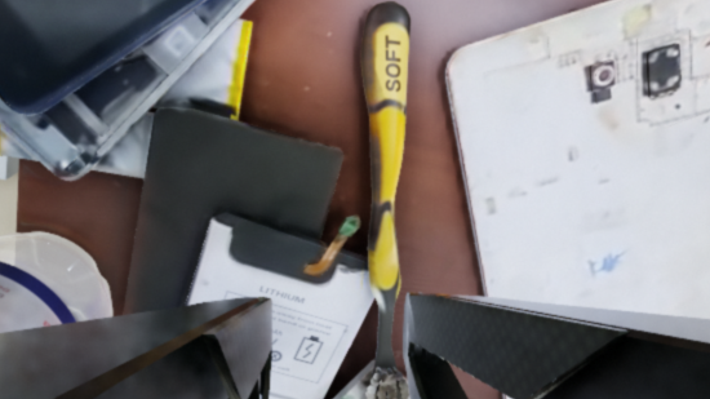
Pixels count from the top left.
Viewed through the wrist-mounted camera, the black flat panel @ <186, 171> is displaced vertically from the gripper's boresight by 2.4 cm up.
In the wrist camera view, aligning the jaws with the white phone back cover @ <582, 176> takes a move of 10.4 cm right and 2.1 cm up.
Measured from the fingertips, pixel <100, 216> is 13.1 cm away.
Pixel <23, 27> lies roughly 12.5 cm from the fingertips.
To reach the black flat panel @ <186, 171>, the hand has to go left.
